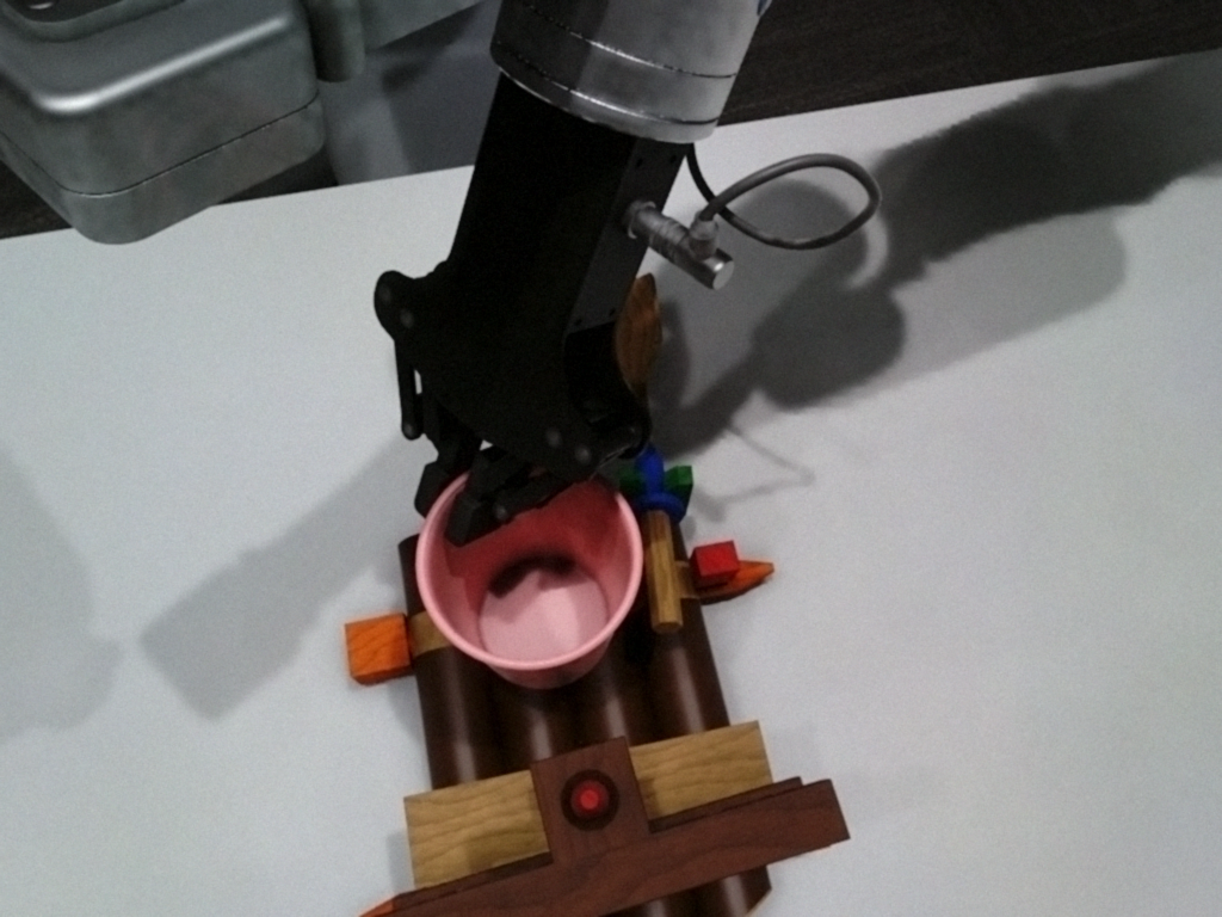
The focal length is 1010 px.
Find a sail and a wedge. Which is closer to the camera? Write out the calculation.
Sail: pixel (630, 874), depth ≈ 21.5 cm
Wedge: pixel (713, 572), depth ≈ 39.1 cm
Comparison: 21.5 < 39.1
Answer: sail
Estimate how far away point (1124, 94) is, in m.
0.543
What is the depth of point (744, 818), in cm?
21.9
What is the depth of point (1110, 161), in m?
0.526
